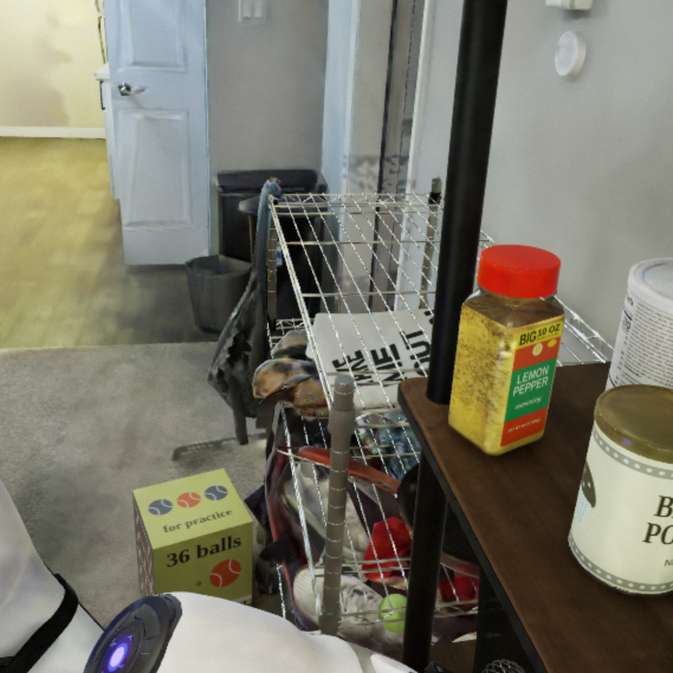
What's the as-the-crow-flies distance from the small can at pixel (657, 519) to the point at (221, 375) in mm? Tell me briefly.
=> 1392 mm or so.
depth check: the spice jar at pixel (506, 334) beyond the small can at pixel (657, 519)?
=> Yep.
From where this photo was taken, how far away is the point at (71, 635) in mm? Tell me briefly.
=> It's roughly 413 mm from the lens.
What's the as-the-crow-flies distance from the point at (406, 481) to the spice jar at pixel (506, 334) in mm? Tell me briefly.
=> Straight line: 633 mm.
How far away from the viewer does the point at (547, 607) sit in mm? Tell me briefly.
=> 398 mm.
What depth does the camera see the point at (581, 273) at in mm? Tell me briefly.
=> Close to 1069 mm.
